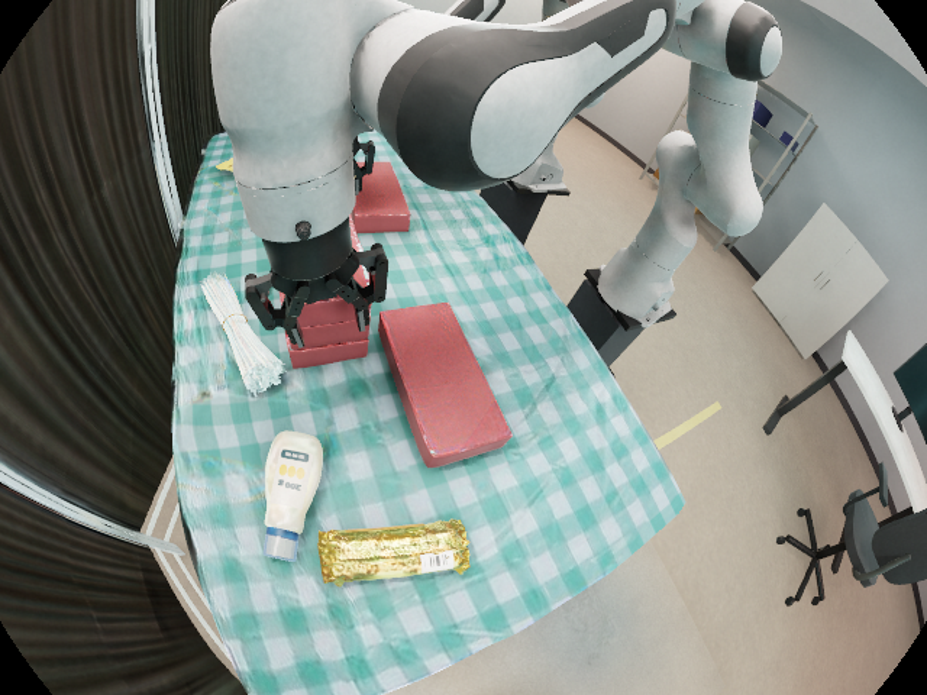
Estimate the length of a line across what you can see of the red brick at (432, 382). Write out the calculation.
Actual span ≈ 11.9 cm
Opposite edges: (398, 394), (479, 366)
Apparent span = sqrt((479 - 398)^2 + (394 - 366)^2) = 86 px
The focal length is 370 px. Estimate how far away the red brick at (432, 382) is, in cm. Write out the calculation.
Depth = focal length * actual span / apparent span = 370 * 11.9 / 86 = 51.2 cm
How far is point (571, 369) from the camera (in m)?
0.627
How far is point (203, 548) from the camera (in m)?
0.313
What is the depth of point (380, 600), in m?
0.349
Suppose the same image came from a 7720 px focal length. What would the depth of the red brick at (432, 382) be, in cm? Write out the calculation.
Depth = focal length * actual span / apparent span = 7720 * 11.9 / 86 = 1068.2 cm
